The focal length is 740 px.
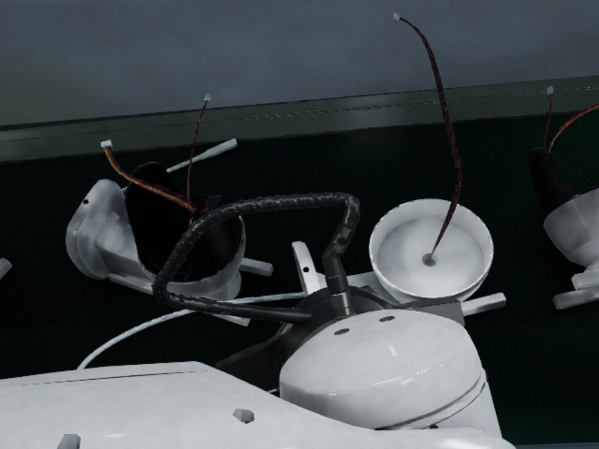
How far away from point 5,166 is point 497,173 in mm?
496

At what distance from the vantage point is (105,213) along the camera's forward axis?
0.628m

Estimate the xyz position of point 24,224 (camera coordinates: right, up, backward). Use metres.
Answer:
(-0.267, 0.000, -0.712)

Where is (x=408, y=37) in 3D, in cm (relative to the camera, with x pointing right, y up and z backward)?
(11.9, 20.3, -80.6)

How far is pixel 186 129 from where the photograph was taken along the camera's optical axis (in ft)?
2.492

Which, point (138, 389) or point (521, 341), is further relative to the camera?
point (521, 341)

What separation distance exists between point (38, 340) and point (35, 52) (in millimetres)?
390

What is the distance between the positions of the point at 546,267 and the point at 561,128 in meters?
0.116

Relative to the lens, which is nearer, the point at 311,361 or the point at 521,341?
the point at 311,361

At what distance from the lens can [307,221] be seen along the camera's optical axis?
677 millimetres

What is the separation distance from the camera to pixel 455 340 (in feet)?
0.823

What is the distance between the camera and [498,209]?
66.2cm

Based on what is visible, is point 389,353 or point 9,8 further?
point 9,8

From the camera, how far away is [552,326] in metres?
0.589

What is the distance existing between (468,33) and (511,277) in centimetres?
30.8

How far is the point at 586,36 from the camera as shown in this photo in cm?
77.6

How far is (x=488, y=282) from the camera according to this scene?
2.030ft
